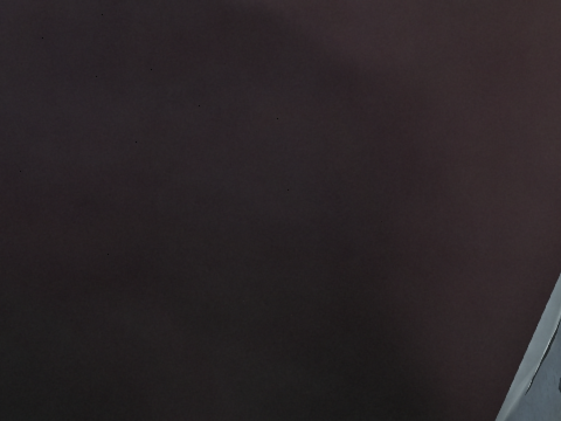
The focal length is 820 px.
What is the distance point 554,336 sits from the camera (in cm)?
11.0

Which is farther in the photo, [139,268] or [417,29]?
[139,268]

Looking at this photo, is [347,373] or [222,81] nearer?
[222,81]

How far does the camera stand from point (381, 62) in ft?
0.447

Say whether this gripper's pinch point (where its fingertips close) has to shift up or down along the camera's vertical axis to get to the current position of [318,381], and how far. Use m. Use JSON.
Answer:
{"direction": "down", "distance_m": 0.033}

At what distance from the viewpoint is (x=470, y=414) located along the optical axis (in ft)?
0.570

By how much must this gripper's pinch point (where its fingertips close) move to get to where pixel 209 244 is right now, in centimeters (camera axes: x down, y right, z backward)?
(0.4, -0.7, -2.2)

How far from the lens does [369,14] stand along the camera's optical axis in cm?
13.2

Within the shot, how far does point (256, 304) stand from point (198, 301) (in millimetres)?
11

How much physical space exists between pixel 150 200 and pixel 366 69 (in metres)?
0.045

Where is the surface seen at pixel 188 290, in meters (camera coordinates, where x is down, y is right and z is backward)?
(0.015, -0.018, -0.157)

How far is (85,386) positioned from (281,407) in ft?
0.133

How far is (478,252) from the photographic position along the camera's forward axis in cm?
15.4

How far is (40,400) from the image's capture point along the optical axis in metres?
0.169

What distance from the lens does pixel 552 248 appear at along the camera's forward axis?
0.155 metres

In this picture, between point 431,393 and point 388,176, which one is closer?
point 388,176

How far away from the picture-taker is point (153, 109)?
13.9 cm

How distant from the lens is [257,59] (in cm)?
13.5

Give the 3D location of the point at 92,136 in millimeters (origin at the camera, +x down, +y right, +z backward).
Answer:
(-13, -32, -141)

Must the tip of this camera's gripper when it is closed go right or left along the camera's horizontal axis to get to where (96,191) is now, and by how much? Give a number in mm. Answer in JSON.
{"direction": "left", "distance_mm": 27}

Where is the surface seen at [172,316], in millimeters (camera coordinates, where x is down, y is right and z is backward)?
(21, -21, -159)

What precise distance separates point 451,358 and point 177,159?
69 mm

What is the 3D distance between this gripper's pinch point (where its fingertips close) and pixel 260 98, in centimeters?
2.3

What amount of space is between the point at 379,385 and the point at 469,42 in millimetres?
73

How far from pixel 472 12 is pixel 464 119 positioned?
1.9 cm
